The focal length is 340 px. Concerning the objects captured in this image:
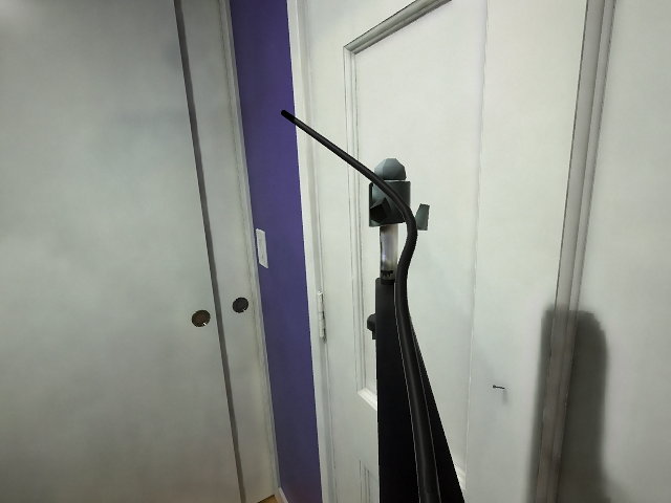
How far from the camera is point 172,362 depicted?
1165mm

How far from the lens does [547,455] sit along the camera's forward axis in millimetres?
389

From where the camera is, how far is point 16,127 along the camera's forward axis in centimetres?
87.3

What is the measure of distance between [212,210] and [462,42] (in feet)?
3.209

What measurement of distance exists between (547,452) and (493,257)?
0.752 feet

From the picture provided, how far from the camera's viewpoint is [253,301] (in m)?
1.314

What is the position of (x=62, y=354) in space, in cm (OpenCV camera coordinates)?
(-80.6, 30.5, 100.4)

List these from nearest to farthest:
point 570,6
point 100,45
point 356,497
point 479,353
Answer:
point 570,6 → point 479,353 → point 356,497 → point 100,45

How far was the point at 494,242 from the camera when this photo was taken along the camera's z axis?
0.397 m

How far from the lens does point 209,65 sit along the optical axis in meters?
1.108

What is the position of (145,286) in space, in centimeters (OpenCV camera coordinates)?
(-60.6, 11.2, 108.4)

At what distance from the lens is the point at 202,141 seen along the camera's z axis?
1.136 meters

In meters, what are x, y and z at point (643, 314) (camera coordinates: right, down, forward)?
(0.272, 0.056, 0.301)

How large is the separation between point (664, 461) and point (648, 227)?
211mm

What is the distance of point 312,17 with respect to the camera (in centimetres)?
65.9

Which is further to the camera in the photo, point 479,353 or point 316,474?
point 316,474

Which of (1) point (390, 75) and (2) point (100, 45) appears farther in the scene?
(2) point (100, 45)

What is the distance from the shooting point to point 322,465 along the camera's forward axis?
0.937 meters

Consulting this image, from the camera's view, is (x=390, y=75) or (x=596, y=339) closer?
(x=596, y=339)

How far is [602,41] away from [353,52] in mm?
391

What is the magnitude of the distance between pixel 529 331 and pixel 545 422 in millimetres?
105

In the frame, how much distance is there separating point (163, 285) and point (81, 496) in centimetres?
72.2

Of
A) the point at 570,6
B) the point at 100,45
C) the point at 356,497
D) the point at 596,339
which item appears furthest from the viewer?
the point at 100,45
